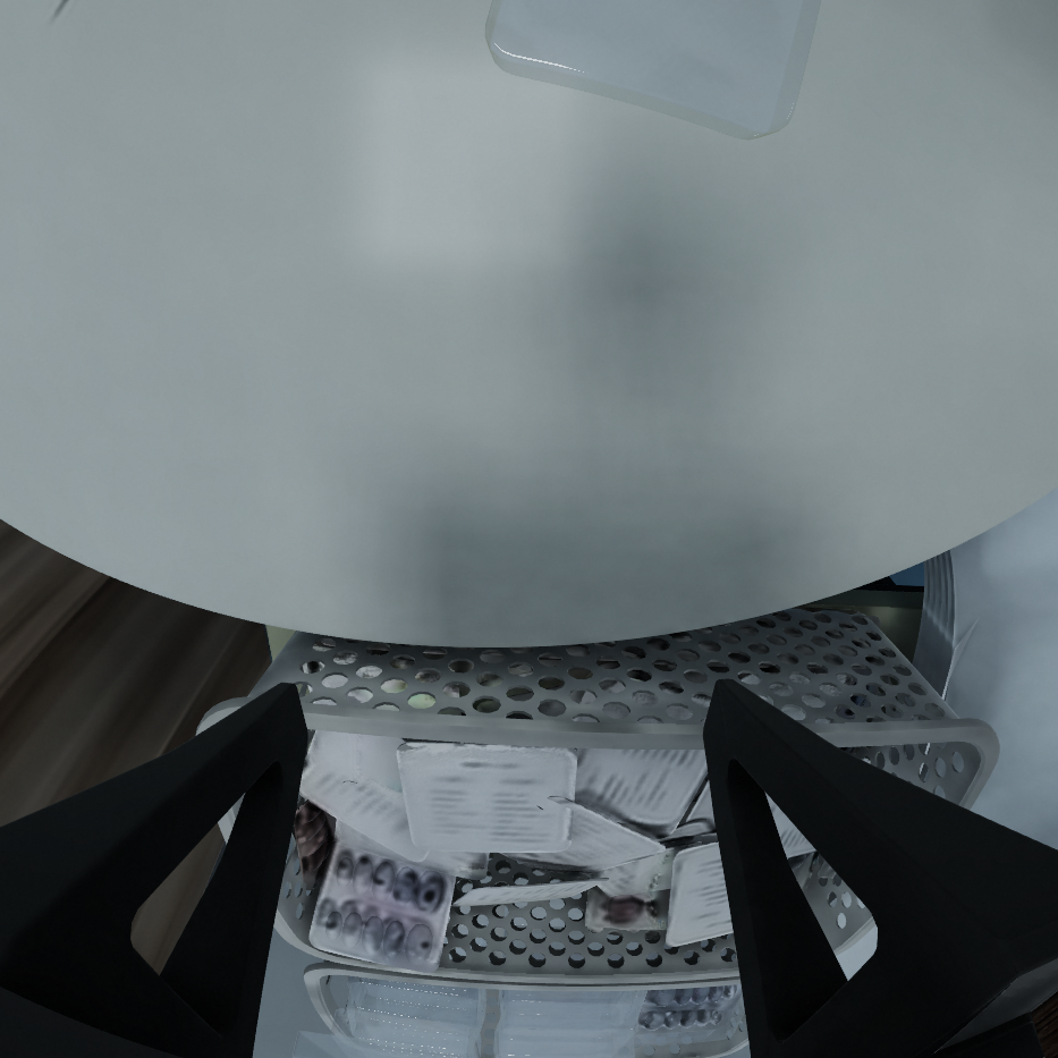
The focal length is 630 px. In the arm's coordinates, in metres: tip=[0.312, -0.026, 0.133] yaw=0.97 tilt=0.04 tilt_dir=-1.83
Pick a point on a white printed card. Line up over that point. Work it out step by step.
White printed card: pixel (471, 818)
Spot straight below the gripper: (520, 514)
Error right in the image ≈ -0.016 m
Error up in the image ≈ -0.126 m
Image right, in the arm's axes = (cos(yaw), sin(yaw)) = (cos(0.97), sin(0.97)) = (0.565, 0.825)
Image up, in the arm's axes = (-sin(yaw), cos(yaw)) = (-0.825, 0.565)
Move = error right × image right + error up × image up = -0.016 × (0.565, 0.825) + (-0.126) × (-0.825, 0.565) = (0.095, -0.084) m
Target = tip + move = (0.312, -0.026) + (0.095, -0.084) = (0.407, -0.110) m
Length of the move = √(0.095² + (-0.084)²) = 0.127 m
Lined up to begin with (within 0.02 m)? 0.127 ≥ 0.02, so no
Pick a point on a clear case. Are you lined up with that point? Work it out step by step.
Clear case: pixel (404, 1005)
Spot straight below the gripper: (520, 514)
Error right in the image ≈ -0.052 m
Error up in the image ≈ -0.264 m
Image right, in the arm's axes = (cos(yaw), sin(yaw)) = (cos(0.97), sin(0.97)) = (0.565, 0.825)
Image up, in the arm's axes = (-sin(yaw), cos(yaw)) = (-0.825, 0.565)
Move = error right × image right + error up × image up = -0.052 × (0.565, 0.825) + (-0.264) × (-0.825, 0.565) = (0.188, -0.192) m
Target = tip + move = (0.312, -0.026) + (0.188, -0.192) = (0.500, -0.218) m
Length of the move = √(0.188² + (-0.192)²) = 0.269 m
Lined up (within 0.02 m)? 0.269 ≥ 0.02, so no
